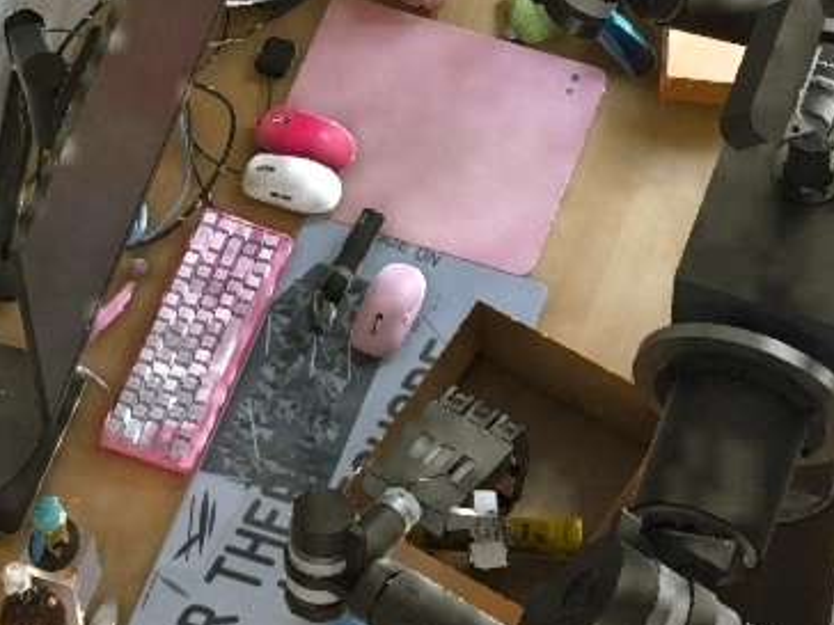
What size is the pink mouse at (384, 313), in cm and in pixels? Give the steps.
Real span: about 11.6 cm
Opposite edges: (366, 352), (409, 265)
Span in pixels = sqrt((409 - 366)^2 + (352 - 265)^2) = 97 px
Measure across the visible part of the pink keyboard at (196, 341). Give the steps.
Real span: about 11.0 cm
Opposite edges: (151, 320), (240, 361)
Span in pixels = sqrt((240 - 151)^2 + (361 - 320)^2) = 98 px
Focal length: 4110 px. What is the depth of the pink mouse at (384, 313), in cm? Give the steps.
Depth = focal length * real span / span in pixels = 4110 * 11.6 / 97 = 491.5 cm
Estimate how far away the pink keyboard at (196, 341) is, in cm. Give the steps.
Depth = focal length * real span / span in pixels = 4110 * 11.0 / 98 = 461.3 cm
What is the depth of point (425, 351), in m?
4.637
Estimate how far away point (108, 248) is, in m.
4.267
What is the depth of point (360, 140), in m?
4.786
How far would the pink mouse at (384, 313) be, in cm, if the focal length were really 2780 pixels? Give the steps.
Depth = focal length * real span / span in pixels = 2780 * 11.6 / 97 = 332.5 cm
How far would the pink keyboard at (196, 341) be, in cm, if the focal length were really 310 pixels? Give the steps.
Depth = focal length * real span / span in pixels = 310 * 11.0 / 98 = 34.8 cm
